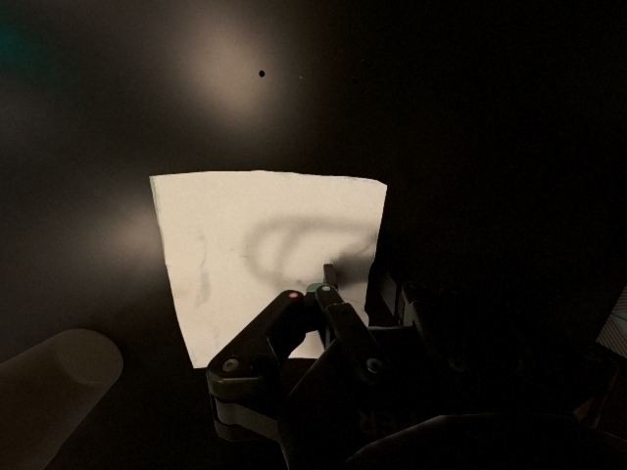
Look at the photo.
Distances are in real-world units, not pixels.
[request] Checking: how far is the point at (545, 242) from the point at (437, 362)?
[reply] approx. 17.0 cm
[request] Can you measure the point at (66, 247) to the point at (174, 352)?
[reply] approx. 11.7 cm
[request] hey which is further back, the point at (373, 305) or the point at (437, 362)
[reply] the point at (373, 305)
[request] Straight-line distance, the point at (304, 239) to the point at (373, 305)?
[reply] approx. 8.0 cm
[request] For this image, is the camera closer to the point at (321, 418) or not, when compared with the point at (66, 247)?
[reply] yes
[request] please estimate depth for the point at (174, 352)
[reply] approx. 18.8 cm
